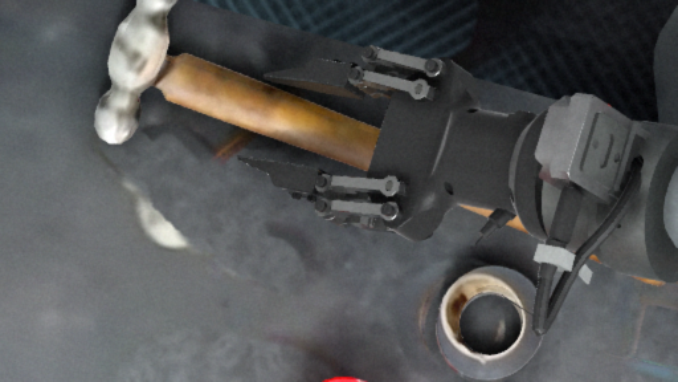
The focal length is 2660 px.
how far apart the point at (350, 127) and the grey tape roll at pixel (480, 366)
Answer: About 14 centimeters
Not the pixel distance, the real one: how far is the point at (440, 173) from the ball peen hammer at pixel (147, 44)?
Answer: About 19 centimeters
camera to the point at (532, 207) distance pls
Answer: About 129 centimeters
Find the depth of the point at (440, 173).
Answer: About 133 centimeters
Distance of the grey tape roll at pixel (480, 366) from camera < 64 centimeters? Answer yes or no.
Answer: No
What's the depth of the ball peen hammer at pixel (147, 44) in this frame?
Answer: About 142 centimeters
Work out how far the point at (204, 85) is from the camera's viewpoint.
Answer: About 142 centimeters
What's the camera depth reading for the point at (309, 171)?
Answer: About 138 centimeters
